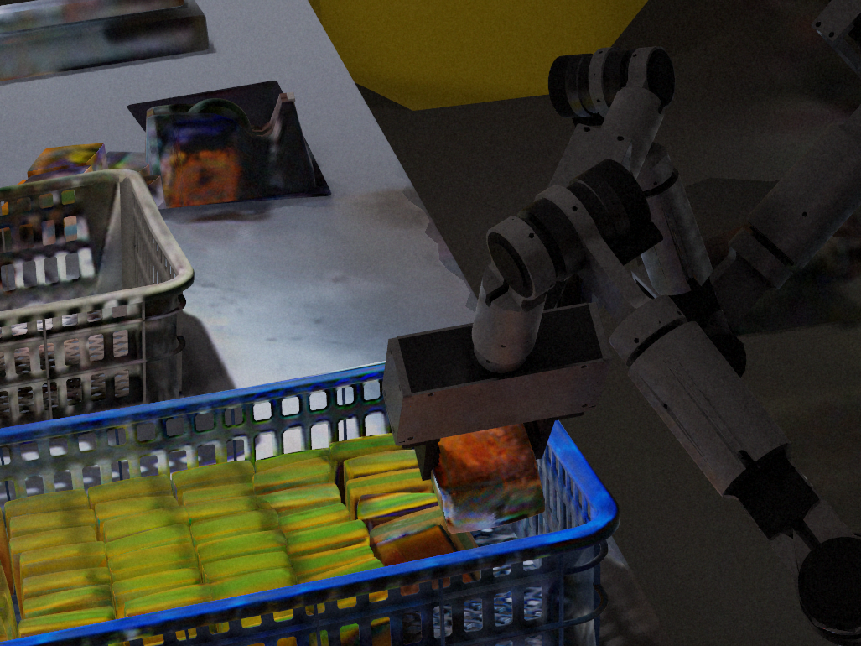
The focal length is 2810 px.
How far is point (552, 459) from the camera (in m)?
2.35
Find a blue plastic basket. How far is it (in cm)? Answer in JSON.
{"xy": [526, 555], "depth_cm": 215.9}
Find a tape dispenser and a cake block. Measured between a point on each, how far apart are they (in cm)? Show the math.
Tape dispenser: at (271, 158), depth ≈ 345.2 cm
Cake block: at (218, 548), depth ≈ 233.0 cm
Difference in the image plane ≈ 39.9 cm
Depth difference = 345.2 - 233.0 = 112.2 cm
Total distance = √(difference in the image plane² + depth difference²) = √(39.9² + 112.2²) = 119.1 cm
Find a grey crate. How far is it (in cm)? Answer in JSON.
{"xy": [111, 283], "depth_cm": 316.6}
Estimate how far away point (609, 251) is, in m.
1.72
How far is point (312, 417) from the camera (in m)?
2.52
